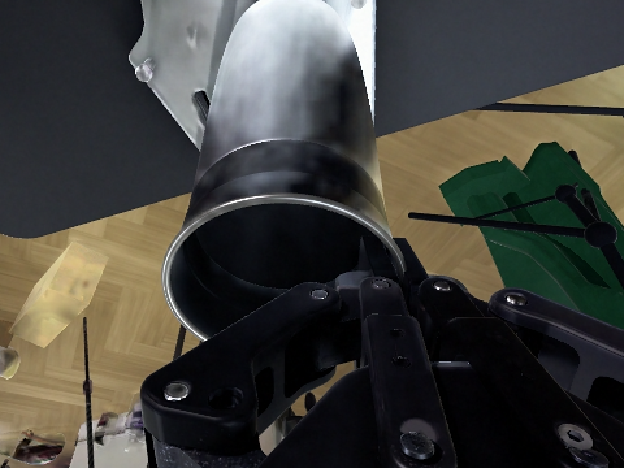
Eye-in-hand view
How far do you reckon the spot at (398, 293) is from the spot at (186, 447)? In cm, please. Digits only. 7
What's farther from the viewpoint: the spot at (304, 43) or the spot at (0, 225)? spot at (0, 225)
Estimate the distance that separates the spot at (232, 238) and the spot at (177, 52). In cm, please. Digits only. 19
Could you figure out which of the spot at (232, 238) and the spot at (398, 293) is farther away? spot at (232, 238)
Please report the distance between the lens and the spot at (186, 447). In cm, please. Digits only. 8
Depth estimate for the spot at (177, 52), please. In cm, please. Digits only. 32
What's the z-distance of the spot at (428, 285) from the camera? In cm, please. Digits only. 13
